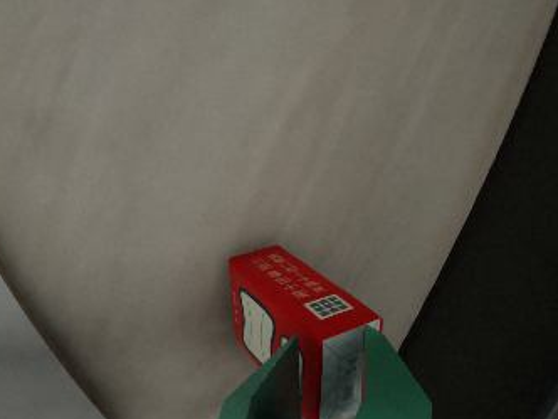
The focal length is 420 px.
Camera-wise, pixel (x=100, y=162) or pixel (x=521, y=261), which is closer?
pixel (x=100, y=162)
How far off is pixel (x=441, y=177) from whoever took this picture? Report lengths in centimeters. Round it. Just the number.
24
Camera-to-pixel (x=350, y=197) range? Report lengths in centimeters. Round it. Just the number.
21
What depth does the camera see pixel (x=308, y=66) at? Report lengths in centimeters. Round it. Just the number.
18
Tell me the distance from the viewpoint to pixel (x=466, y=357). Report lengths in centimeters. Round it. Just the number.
23
